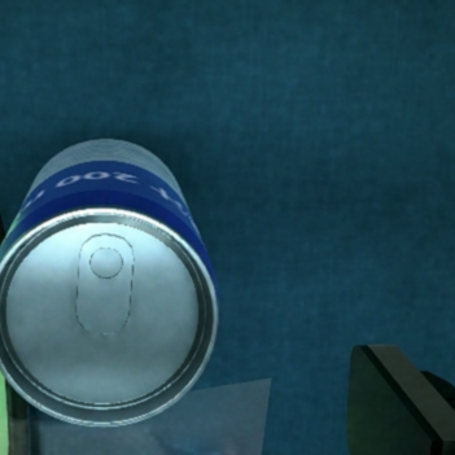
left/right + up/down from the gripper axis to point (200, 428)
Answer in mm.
32 mm to the right / 79 mm down
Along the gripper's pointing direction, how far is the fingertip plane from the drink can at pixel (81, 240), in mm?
27 mm
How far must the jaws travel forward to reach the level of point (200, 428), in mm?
128 mm
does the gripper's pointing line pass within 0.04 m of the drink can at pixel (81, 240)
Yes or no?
yes
